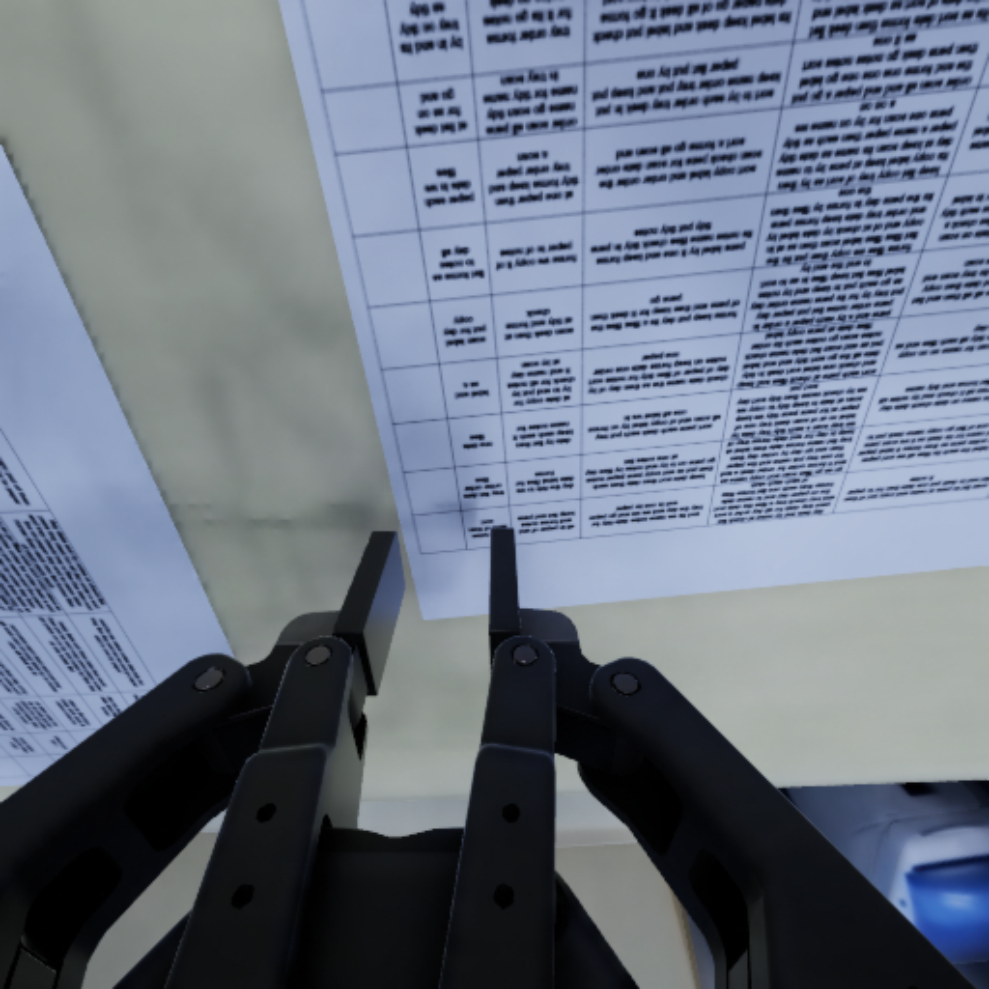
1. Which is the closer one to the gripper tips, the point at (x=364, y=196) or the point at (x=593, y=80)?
the point at (x=364, y=196)
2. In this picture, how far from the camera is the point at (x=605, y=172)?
around 4.1 in
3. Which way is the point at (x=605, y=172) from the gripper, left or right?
right
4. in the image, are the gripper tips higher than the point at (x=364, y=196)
no
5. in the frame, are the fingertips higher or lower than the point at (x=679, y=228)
lower
